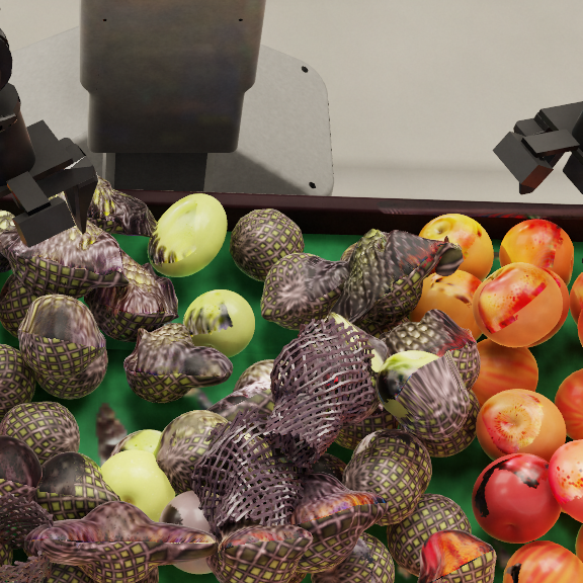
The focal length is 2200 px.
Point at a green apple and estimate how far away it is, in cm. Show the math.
Position in the image: (191, 221)
Edge pixels: (155, 269), (220, 204)
Span in pixels = √((220 - 155)² + (269 - 204)²) = 92 px
Real span ≈ 8.9 cm
Distance from the camera = focal length · real span / span in pixels = 2200 · 8.9 / 92 = 212.8 cm
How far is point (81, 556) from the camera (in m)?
1.85
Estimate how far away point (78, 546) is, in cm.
184.2
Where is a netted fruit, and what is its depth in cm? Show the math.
Position in the image: (60, 351)
Edge pixels: (38, 298), (77, 374)
Span in pixels = √((77 - 38)² + (374 - 298)²) = 85 px
Real span ≈ 7.7 cm
Distance from the camera = focal length · real span / span in pixels = 2200 · 7.7 / 85 = 199.3 cm
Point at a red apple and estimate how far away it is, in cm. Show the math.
Position in the image: (508, 496)
Edge pixels: (502, 456), (526, 542)
Span in pixels = √((526 - 502)² + (542 - 456)²) = 89 px
Real span ≈ 7.8 cm
Distance from the camera = focal length · real span / span in pixels = 2200 · 7.8 / 89 = 192.8 cm
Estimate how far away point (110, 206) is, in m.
2.10
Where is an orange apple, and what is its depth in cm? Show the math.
Position in the image: (509, 306)
Edge pixels: (486, 336), (548, 274)
Span in pixels = √((548 - 486)² + (336 - 274)²) = 88 px
Real span ≈ 7.9 cm
Distance from the camera = focal length · real span / span in pixels = 2200 · 7.9 / 88 = 197.5 cm
